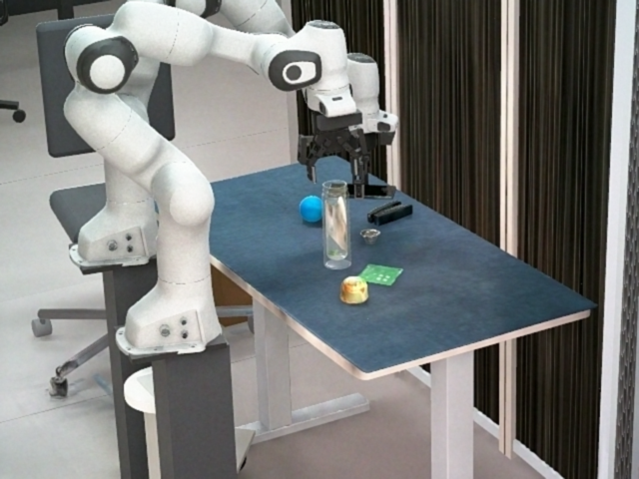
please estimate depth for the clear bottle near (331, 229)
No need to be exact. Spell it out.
three hundred seventy-eight centimetres

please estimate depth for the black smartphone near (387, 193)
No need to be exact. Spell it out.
three hundred ninety-six centimetres

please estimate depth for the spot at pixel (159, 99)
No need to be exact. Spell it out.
five hundred five centimetres

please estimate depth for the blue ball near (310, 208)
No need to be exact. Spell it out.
four hundred six centimetres

